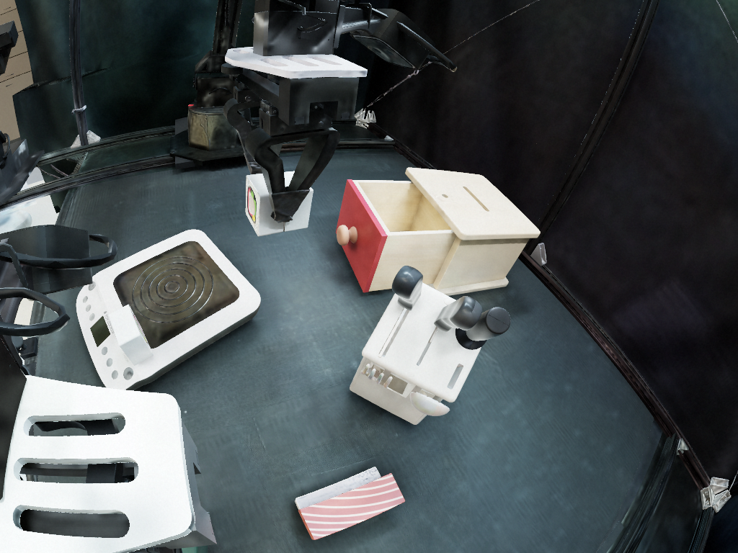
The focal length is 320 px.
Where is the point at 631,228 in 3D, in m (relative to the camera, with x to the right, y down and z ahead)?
(0.393, -0.072, 0.364)

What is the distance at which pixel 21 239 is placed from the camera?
6.7cm

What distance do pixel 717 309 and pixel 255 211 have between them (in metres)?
0.582

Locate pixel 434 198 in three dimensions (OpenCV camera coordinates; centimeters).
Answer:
(8.0, -9.5, 37.9)

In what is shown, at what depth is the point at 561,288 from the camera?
0.474 m

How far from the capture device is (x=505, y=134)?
20.36 inches

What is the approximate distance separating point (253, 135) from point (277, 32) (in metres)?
0.065

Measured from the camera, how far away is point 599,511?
22.7 centimetres

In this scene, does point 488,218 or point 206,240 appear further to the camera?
point 488,218

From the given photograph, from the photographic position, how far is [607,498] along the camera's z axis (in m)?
0.239

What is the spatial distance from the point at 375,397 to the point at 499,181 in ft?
1.552

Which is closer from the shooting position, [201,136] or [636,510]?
[636,510]

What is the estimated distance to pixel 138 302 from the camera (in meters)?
0.261

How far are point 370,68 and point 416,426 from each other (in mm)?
849

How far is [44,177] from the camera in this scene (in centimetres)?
46.9

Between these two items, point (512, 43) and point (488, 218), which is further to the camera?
point (512, 43)

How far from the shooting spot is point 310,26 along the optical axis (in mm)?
149
